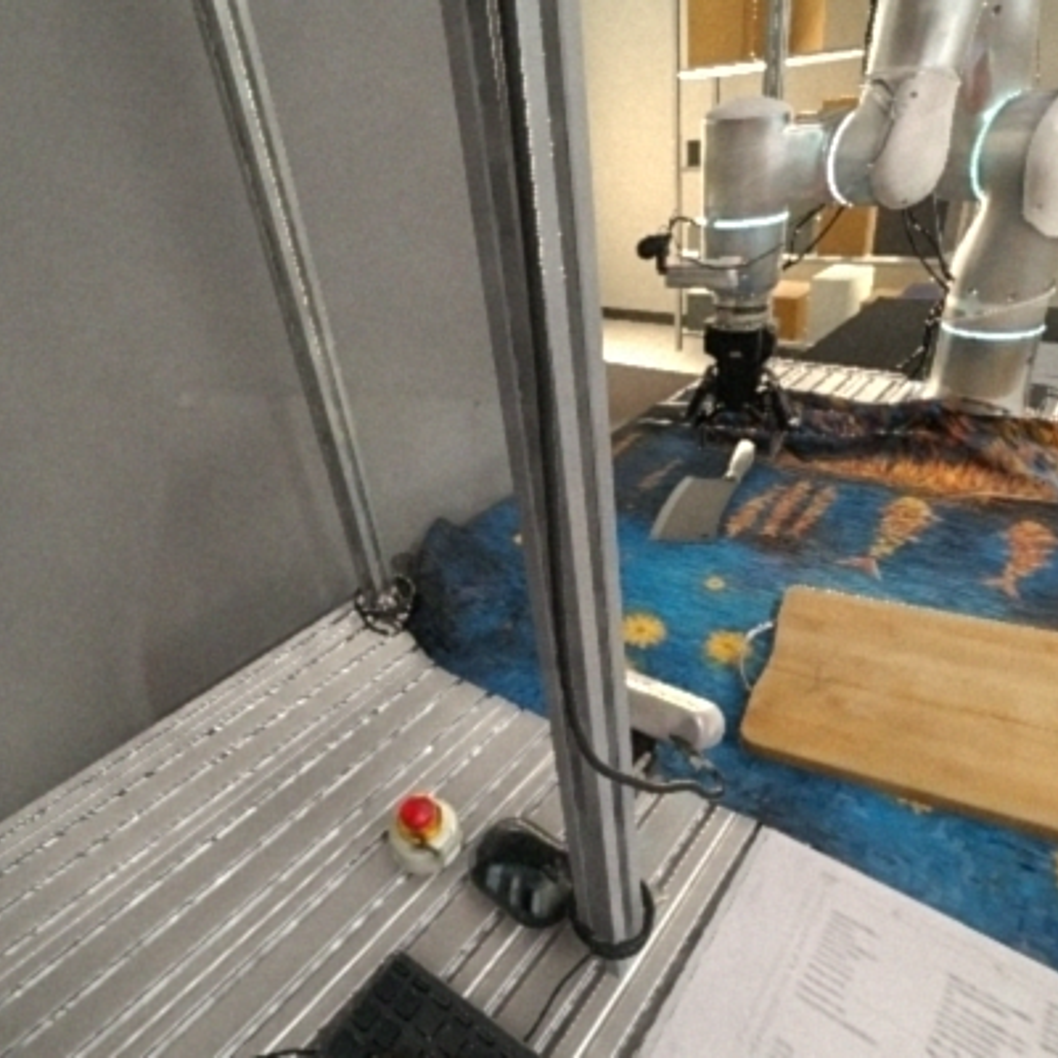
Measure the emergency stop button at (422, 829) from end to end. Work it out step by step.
Physical size ≈ 5.6 cm
Edges: (412, 796), (436, 869)
Size in the image = √((436 - 412)² + (869 - 796)²) = 77 px
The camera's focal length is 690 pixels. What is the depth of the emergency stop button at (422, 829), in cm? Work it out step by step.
Distance = focal length · physical size / size in the image = 690 · 5.6 / 77 = 50.2 cm
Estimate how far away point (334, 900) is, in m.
0.511
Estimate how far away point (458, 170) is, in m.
0.839
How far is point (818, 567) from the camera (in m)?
0.807
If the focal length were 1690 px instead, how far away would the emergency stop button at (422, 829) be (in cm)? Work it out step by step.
Distance = focal length · physical size / size in the image = 1690 · 5.6 / 77 = 122.9 cm
